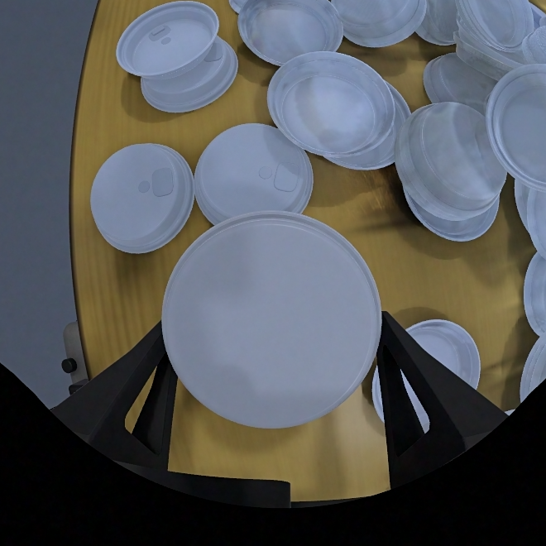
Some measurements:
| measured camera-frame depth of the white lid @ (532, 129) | 14.2 centimetres. |
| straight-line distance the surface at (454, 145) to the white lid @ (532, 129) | 6.0 centimetres. |
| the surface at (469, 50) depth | 16.4 centimetres. |
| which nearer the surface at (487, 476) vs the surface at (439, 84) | The surface at (487, 476). |
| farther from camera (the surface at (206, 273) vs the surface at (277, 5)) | The surface at (277, 5). |
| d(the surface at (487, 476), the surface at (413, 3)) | 27.6 centimetres. |
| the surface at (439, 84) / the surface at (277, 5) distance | 15.2 centimetres. |
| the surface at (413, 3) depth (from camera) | 16.1 centimetres. |
